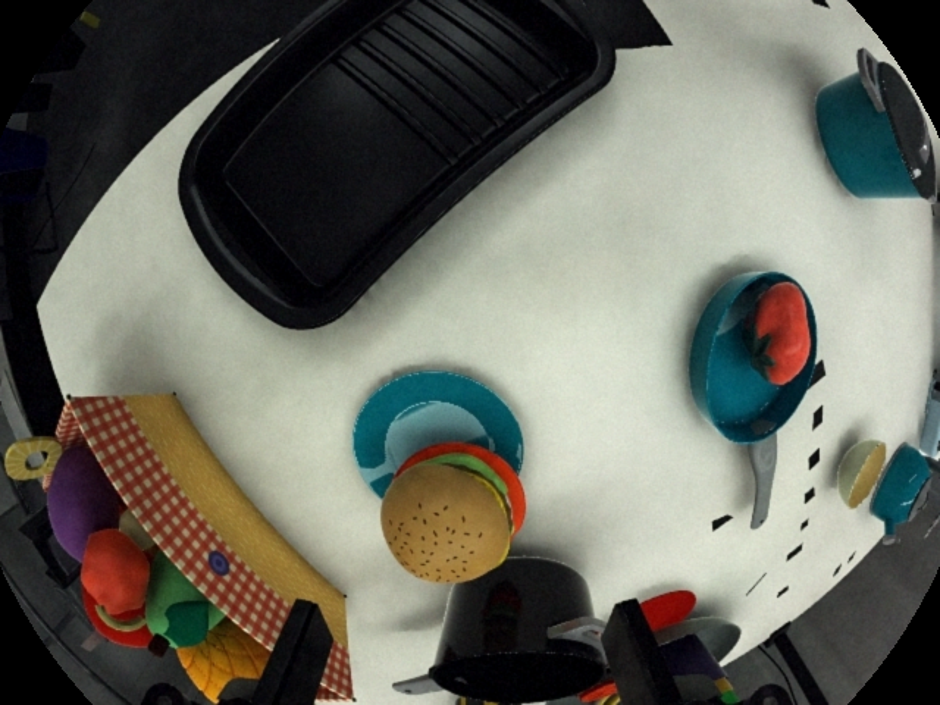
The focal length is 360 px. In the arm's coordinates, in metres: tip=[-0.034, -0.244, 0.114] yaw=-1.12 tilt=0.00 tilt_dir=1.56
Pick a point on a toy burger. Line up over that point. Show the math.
Toy burger: at (473, 505)
Spot straight below the gripper: (469, 485)
Offset right in the picture ≈ 0.002 m
Offset up in the picture ≈ -0.008 m
Picture right, in the arm's axes = (cos(yaw), sin(yaw)) = (cos(-1.12), sin(-1.12)) = (0.436, -0.900)
Picture up, in the arm's axes = (-sin(yaw), cos(yaw)) = (0.900, 0.436)
Move = offset right · picture right + offset up · picture up = 0.002 · (0.436, -0.900) + (-0.008) · (0.900, 0.436) = (-0.006, -0.005) m
Target = tip + move = (-0.034, -0.244) + (-0.006, -0.005) = (-0.040, -0.249) m
Distance to move = √((-0.006)² + (-0.005)²) = 0.008 m
Lined up before the move (within 0.02 m)? 0.008 < 0.02, so yes
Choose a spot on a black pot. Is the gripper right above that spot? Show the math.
Black pot: at (533, 633)
Spot straight below the gripper: (469, 485)
Offset right in the picture ≈ 0.036 m
Offset up in the picture ≈ -0.089 m
Picture right, in the arm's axes = (cos(yaw), sin(yaw)) = (cos(-1.12), sin(-1.12)) = (0.436, -0.900)
Picture up, in the arm's axes = (-sin(yaw), cos(yaw)) = (0.900, 0.436)
Move = offset right · picture right + offset up · picture up = 0.036 · (0.436, -0.900) + (-0.089) · (0.900, 0.436) = (-0.064, -0.071) m
Target = tip + move = (-0.034, -0.244) + (-0.064, -0.071) = (-0.098, -0.315) m
Distance to move = √((-0.064)² + (-0.071)²) = 0.096 m
Lined up (within 0.02 m)? 0.096 ≥ 0.02, so no
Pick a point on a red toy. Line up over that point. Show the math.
Red toy: at (777, 359)
Spot straight below the gripper: (469, 485)
Offset right in the picture ≈ 0.175 m
Offset up in the picture ≈ 0.060 m
Picture right, in the arm's axes = (cos(yaw), sin(yaw)) = (cos(-1.12), sin(-1.12)) = (0.436, -0.900)
Picture up, in the arm's axes = (-sin(yaw), cos(yaw)) = (0.900, 0.436)
Move = offset right · picture right + offset up · picture up = 0.175 · (0.436, -0.900) + 0.060 · (0.900, 0.436) = (0.130, -0.131) m
Target = tip + move = (-0.034, -0.244) + (0.130, -0.131) = (0.096, -0.375) m
Distance to move = √(0.130² + (-0.131)²) = 0.185 m
Lined up before the move (within 0.02 m)? 0.185 ≥ 0.02, so no
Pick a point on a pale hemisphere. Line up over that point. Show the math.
Pale hemisphere: at (849, 482)
Spot straight below the gripper: (469, 485)
Offset right in the picture ≈ 0.378 m
Offset up in the picture ≈ -0.071 m
Picture right, in the arm's axes = (cos(yaw), sin(yaw)) = (cos(-1.12), sin(-1.12)) = (0.436, -0.900)
Picture up, in the arm's axes = (-sin(yaw), cos(yaw)) = (0.900, 0.436)
Move = offset right · picture right + offset up · picture up = 0.378 · (0.436, -0.900) + (-0.071) · (0.900, 0.436) = (0.101, -0.371) m
Target = tip + move = (-0.034, -0.244) + (0.101, -0.371) = (0.067, -0.615) m
Distance to move = √(0.101² + (-0.371)²) = 0.385 m
Lined up before the move (within 0.02 m)? 0.385 ≥ 0.02, so no
